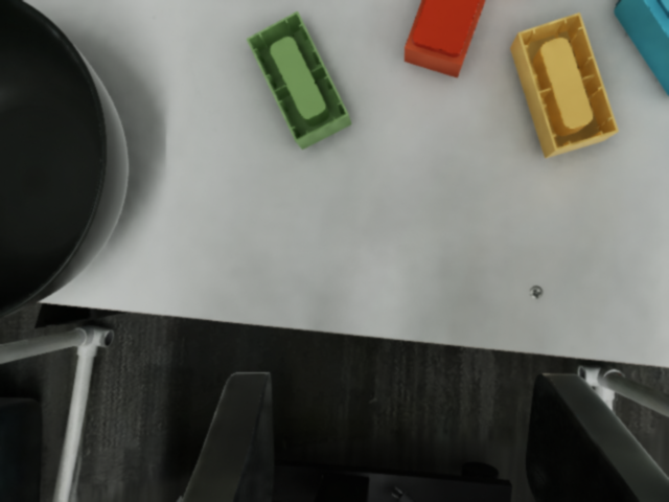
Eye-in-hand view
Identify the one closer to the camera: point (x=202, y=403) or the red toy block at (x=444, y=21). the red toy block at (x=444, y=21)
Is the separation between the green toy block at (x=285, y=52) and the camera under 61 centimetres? yes
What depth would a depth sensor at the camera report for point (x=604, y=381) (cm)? roughly 100.6 centimetres
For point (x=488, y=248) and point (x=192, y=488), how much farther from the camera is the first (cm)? roughly 22.9 centimetres
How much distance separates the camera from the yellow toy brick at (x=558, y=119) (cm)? roughly 27.1 centimetres
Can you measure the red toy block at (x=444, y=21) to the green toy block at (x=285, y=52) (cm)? roughly 8.5 centimetres
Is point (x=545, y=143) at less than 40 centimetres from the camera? yes
